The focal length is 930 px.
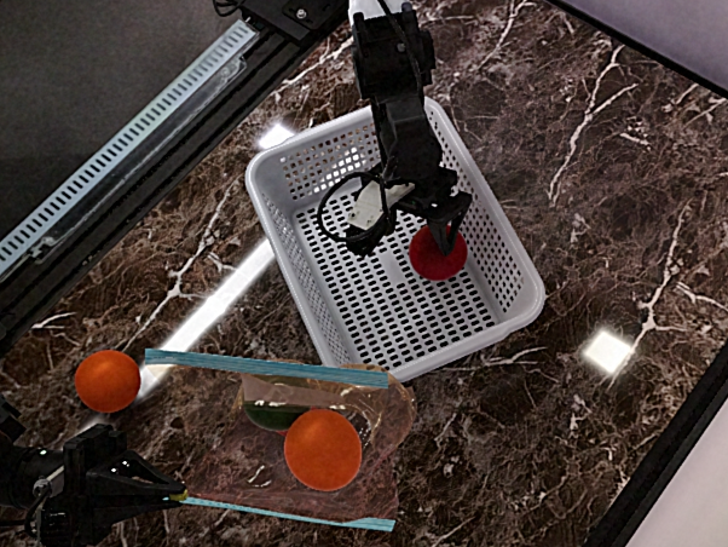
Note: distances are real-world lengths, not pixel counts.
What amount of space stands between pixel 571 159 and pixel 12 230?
767mm

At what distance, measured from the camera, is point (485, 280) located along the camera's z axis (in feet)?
3.831

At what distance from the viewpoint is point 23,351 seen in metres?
1.187

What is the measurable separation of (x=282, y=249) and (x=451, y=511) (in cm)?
36.2

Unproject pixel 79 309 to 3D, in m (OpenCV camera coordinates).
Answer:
(-0.371, 0.046, 1.209)

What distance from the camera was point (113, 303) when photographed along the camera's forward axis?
1.209 m

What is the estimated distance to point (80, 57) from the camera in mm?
1393

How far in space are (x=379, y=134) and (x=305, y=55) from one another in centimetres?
38.0

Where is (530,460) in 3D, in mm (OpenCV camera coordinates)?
(194, 218, 1080)

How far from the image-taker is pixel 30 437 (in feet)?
3.725

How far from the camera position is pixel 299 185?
122.1cm

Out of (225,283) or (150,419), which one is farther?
(225,283)

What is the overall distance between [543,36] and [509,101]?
0.126 m

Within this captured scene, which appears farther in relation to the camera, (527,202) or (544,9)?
(544,9)

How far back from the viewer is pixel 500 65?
1.338 meters

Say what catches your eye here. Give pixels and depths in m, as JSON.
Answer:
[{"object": "clear zip top bag", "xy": [201, 383], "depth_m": 0.852}, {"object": "orange fake food", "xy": [336, 452], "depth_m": 0.861}, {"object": "grey plastic basket", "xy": [266, 162], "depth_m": 1.172}, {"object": "red fake food", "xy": [428, 249], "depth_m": 1.130}]

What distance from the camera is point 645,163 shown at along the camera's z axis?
124.8cm

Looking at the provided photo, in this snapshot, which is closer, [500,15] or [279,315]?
[279,315]
